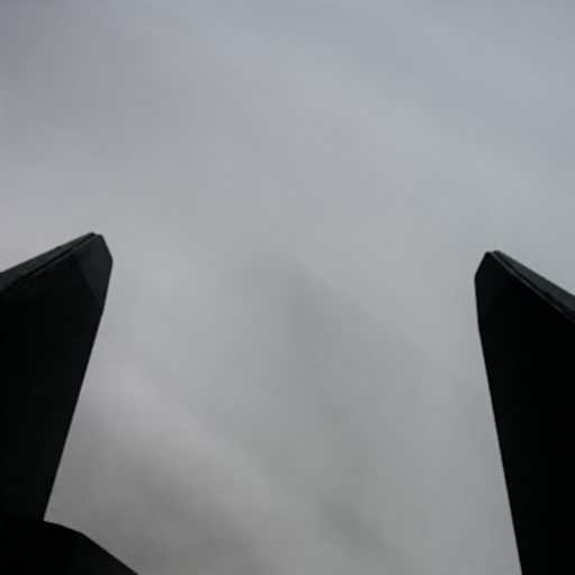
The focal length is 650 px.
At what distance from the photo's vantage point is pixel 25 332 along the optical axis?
0.113 metres

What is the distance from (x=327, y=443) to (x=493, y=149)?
0.426 feet

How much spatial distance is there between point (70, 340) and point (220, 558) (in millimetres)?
82

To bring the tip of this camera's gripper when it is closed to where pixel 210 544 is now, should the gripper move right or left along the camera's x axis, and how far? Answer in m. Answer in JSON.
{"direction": "left", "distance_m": 0.022}

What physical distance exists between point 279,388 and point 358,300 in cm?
4.0

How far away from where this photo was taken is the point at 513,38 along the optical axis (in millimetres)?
276

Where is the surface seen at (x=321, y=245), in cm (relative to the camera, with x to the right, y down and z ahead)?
(1.2, -1.5, 22.7)

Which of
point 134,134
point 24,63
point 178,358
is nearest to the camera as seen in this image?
point 178,358

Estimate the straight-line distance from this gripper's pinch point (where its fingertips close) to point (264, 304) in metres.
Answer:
0.073

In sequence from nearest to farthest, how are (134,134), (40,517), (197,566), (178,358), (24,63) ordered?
(40,517) < (197,566) < (178,358) < (134,134) < (24,63)

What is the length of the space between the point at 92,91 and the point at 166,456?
157 millimetres

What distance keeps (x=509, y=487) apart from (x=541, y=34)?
0.219 meters

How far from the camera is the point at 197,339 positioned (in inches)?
8.27

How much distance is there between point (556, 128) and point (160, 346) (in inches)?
6.71

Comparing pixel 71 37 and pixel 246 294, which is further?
pixel 71 37

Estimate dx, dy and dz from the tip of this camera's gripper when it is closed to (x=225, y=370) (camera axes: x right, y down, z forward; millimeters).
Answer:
(-20, 38, 60)

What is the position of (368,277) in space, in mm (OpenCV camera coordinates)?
(28, -3, 220)

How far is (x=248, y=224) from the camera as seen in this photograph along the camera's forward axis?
9.14 inches

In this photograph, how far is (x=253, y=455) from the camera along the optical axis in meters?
0.191

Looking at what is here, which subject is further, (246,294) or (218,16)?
(218,16)

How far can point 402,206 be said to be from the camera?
9.22 inches

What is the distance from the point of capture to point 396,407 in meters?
0.197

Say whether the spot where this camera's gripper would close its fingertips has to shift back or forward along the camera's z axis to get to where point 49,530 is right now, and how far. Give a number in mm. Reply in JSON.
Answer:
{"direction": "back", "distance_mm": 113}

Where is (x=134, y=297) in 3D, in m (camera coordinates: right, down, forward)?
(-0.052, 0.003, 0.219)

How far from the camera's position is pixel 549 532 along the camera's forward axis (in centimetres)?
10.9

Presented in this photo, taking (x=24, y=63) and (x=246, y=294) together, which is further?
(x=24, y=63)

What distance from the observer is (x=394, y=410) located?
0.197m
